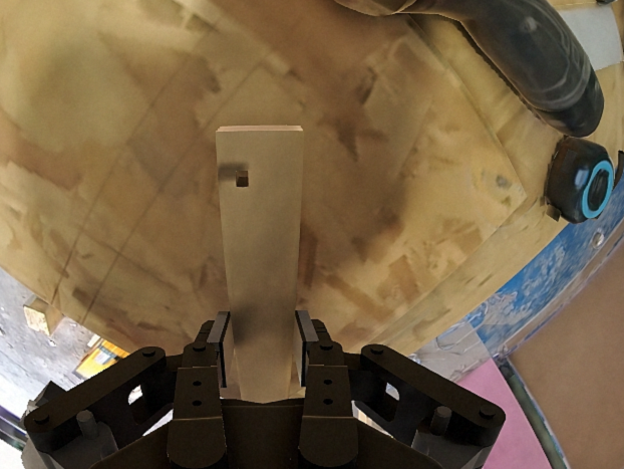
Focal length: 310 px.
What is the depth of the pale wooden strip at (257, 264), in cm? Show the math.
Real size ≈ 3.1 cm
Endpoints: (224, 264), (297, 264)
Size in the image = 297 - 224 = 73 px
Distance from the camera = focal length × real size / size in the image = 310 × 3.1 / 73 = 13.2 cm
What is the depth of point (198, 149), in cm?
15.9
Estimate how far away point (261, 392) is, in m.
0.177
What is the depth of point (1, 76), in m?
0.120
